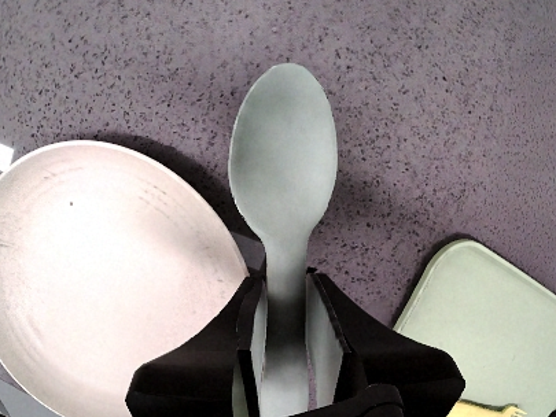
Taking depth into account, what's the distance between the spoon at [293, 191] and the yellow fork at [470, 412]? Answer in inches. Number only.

11.8

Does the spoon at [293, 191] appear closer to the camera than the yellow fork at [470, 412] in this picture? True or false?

True.

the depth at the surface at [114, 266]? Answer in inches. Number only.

7.2

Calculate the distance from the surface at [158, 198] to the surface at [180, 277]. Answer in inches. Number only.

2.0

